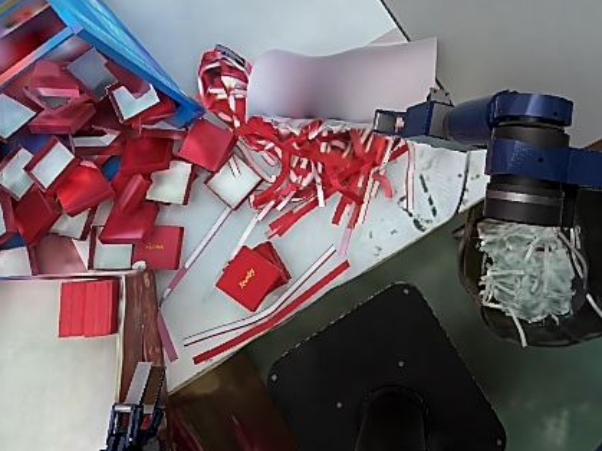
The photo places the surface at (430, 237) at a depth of 67.5 inches.
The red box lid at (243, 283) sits 39.0 inches from the camera.
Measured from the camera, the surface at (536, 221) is 13.7 inches away.
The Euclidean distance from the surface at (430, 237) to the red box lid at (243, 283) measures 36.4 inches.
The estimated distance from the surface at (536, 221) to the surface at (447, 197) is 26.1 inches.
